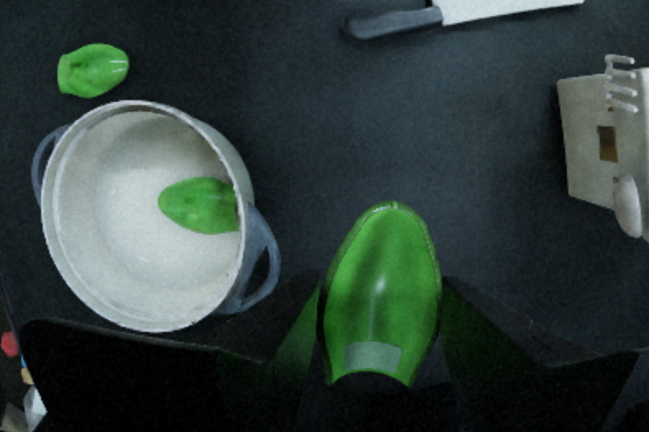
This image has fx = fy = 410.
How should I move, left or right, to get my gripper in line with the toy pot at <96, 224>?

Left.

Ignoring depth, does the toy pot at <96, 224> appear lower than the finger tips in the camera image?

Nope.

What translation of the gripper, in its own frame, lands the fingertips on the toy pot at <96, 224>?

0.161 meters left, then 0.021 meters down, then 0.101 meters forward.

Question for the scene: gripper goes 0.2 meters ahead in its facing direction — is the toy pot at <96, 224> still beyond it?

Nope.

